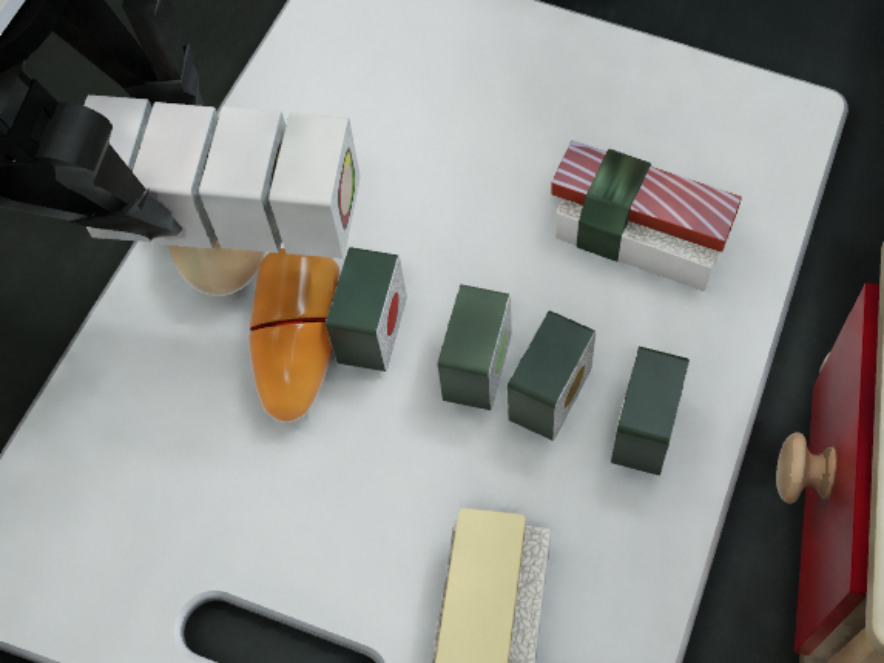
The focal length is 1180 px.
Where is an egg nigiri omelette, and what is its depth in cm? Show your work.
Location: (474, 577)
Opposite edges: (447, 584), (516, 593)
Span in pixels = √((516 − 447)² + (593 − 584)²) = 70 px
Physical span ≈ 2.4 cm
Distance from the camera = focal length × physical span / span in pixels = 1180 × 2.4 / 70 = 40.5 cm
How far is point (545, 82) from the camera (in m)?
0.563
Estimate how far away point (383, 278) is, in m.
0.465
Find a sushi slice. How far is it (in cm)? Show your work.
Location: (477, 373)
Opposite edges: (460, 403), (489, 289)
Span in pixels = √((489 − 460)² + (403 − 289)²) = 118 px
Physical span ≈ 4.9 cm
Distance from the camera = focal length × physical span / span in pixels = 1180 × 4.9 / 118 = 49.0 cm
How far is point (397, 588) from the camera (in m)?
0.443
